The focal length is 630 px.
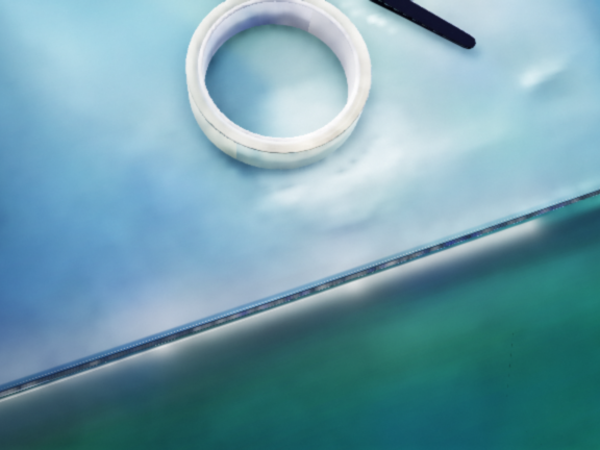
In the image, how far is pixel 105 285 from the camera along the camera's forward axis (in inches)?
10.84

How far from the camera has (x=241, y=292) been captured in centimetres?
28.1

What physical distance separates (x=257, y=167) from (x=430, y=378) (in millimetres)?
124

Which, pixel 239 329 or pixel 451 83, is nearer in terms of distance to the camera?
pixel 239 329

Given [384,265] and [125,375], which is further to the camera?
[384,265]

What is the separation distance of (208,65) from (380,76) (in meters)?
0.086

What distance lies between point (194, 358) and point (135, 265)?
0.161 feet

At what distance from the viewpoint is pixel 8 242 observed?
0.276m

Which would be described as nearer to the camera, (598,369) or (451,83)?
(598,369)

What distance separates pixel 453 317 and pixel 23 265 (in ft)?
0.637

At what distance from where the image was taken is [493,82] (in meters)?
0.325

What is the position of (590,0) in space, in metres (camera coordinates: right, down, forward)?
(0.155, -0.120, 0.346)

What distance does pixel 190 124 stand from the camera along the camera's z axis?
0.301m

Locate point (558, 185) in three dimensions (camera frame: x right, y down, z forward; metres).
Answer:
(0.126, -0.019, 0.313)

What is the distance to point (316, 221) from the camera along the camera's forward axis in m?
0.294

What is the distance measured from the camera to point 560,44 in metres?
0.336

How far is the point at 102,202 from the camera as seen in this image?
0.286 metres
